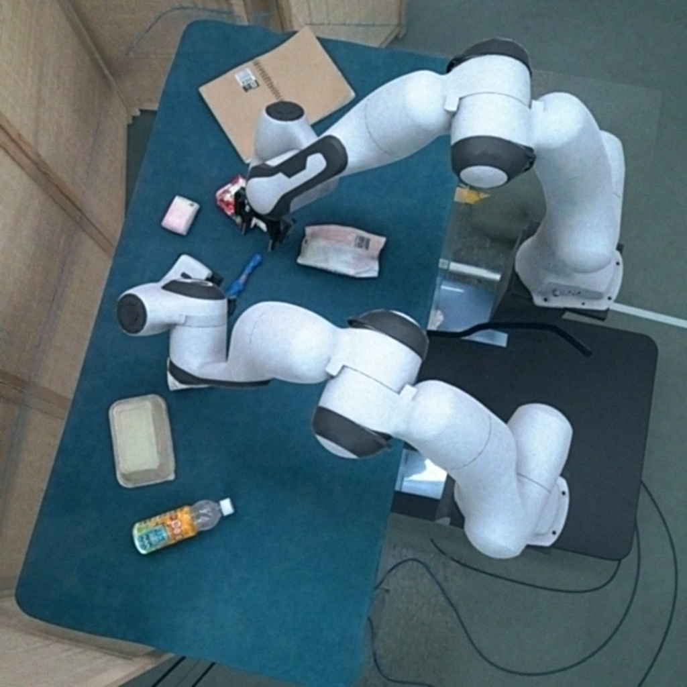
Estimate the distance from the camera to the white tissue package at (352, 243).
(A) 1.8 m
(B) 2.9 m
(A)
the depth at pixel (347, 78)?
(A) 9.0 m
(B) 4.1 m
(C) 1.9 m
(C)
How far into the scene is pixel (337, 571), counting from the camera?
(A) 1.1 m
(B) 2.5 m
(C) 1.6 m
(C)
